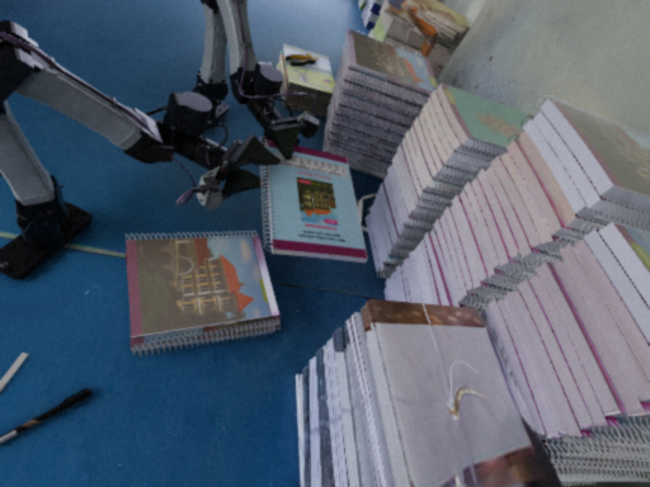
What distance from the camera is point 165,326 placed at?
2.286 ft

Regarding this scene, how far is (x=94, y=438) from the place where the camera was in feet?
2.02

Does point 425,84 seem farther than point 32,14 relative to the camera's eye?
No

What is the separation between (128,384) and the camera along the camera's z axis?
681mm

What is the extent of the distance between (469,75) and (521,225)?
3.459 ft

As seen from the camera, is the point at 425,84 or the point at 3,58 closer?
the point at 3,58

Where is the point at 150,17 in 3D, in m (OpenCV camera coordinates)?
(-0.699, -0.907, 1.450)

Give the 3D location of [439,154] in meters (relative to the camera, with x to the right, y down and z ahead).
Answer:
(0.261, -0.203, 0.823)

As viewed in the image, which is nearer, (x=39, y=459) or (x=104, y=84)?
(x=39, y=459)

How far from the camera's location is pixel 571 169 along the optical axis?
21.07 inches

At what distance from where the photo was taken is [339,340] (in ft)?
1.98

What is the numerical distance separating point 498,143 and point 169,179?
833 millimetres

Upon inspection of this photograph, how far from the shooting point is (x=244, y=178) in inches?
31.57

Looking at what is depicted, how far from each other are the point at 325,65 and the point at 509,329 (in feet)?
4.29

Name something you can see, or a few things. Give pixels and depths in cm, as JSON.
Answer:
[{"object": "spiral notebook", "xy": [326, 199], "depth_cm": 81.7}]

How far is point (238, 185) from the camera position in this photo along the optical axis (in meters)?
0.79

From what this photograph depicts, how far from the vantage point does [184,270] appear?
2.548ft

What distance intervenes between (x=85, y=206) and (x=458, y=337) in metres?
0.87
